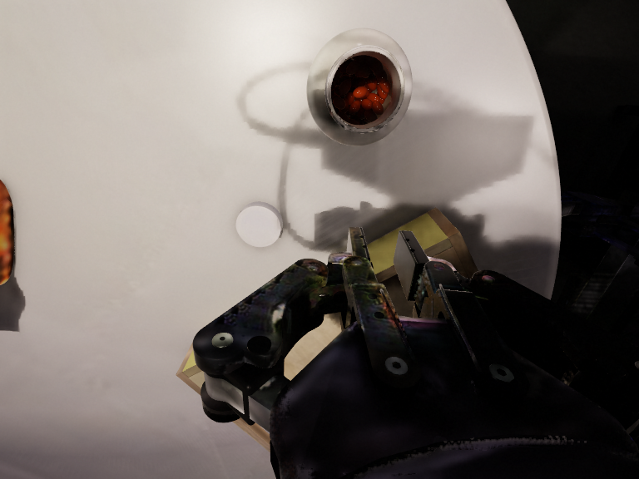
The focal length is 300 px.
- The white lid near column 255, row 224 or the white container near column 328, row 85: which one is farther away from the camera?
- The white lid
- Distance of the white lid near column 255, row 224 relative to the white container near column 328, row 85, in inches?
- 5.8 in
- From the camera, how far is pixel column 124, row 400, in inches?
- 15.0 in
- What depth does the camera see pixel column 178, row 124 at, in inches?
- 9.2 in
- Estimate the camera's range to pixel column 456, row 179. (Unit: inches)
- 9.9 in
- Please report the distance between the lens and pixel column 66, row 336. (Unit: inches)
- 13.1 in
